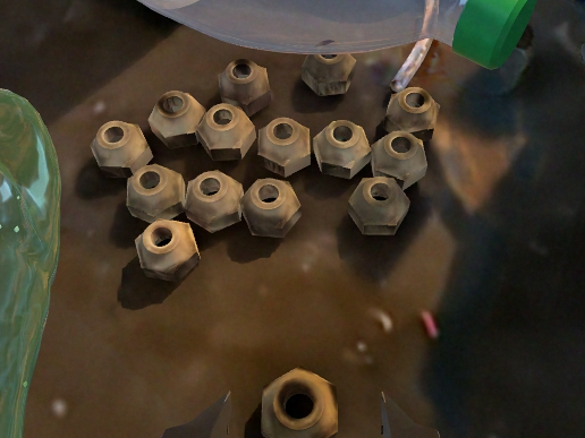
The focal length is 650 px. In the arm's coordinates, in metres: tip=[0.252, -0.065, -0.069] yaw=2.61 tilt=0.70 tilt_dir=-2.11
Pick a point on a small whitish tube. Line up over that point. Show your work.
Small whitish tube: at (400, 84)
Spot straight below the gripper: (305, 406)
Error right in the image ≈ 0.038 m
Error up in the image ≈ 0.131 m
Image right, in the arm's axes = (cos(yaw), sin(yaw)) = (cos(2.61), sin(2.61)) = (-0.862, 0.507)
Image up, in the arm's axes = (-sin(yaw), cos(yaw)) = (-0.507, -0.862)
Move = error right × image right + error up × image up = 0.038 × (-0.862, 0.507) + 0.131 × (-0.507, -0.862) = (-0.099, -0.094) m
Target = tip + move = (0.252, -0.065) + (-0.099, -0.094) = (0.153, -0.159) m
Distance to move = √((-0.099)² + (-0.094)²) = 0.137 m
Lined up before the move (within 0.02 m)? 0.137 ≥ 0.02, so no
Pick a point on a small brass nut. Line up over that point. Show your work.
Small brass nut: at (363, 206)
Spot straight below the gripper: (305, 406)
Error right in the image ≈ 0.020 m
Error up in the image ≈ 0.069 m
Image right, in the arm's axes = (cos(yaw), sin(yaw)) = (cos(2.61), sin(2.61)) = (-0.862, 0.507)
Image up, in the arm's axes = (-sin(yaw), cos(yaw)) = (-0.507, -0.862)
Move = error right × image right + error up × image up = 0.020 × (-0.862, 0.507) + 0.069 × (-0.507, -0.862) = (-0.052, -0.049) m
Target = tip + move = (0.252, -0.065) + (-0.052, -0.049) = (0.200, -0.114) m
Distance to move = √((-0.052)² + (-0.049)²) = 0.071 m
Lined up before the move (within 0.02 m)? 0.071 ≥ 0.02, so no
